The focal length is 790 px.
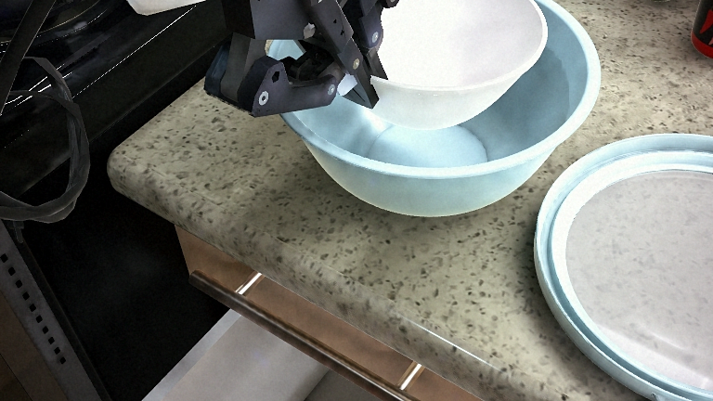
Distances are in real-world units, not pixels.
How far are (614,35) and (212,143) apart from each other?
0.303m

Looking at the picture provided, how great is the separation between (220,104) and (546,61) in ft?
0.724

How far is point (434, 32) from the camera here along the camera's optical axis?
0.478m

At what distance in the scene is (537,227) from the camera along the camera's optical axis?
441mm

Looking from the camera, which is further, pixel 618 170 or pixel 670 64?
pixel 670 64

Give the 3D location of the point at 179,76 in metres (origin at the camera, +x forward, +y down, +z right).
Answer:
(0.548, -0.086, -0.122)

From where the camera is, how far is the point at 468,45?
470 millimetres

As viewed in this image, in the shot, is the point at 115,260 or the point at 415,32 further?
the point at 115,260

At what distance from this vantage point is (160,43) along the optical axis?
0.518 meters

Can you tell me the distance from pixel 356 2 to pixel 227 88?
0.068m

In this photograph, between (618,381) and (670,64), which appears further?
(670,64)

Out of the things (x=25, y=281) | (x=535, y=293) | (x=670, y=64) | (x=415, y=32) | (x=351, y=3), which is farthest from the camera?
(x=670, y=64)

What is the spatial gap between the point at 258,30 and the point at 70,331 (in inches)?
14.32

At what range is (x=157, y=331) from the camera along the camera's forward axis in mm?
653

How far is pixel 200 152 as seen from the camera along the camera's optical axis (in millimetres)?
517

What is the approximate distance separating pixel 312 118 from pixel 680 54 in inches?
10.90

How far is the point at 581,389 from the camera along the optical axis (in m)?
0.392

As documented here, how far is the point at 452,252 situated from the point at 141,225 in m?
0.247

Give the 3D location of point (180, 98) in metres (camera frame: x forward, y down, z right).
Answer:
(0.555, -0.071, -0.123)

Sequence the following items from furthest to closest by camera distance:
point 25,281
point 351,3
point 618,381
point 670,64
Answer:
point 670,64 → point 25,281 → point 618,381 → point 351,3

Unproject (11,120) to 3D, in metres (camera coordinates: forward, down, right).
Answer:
(0.460, -0.047, -0.200)

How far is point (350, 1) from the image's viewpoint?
0.340 m

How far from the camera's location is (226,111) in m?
0.544
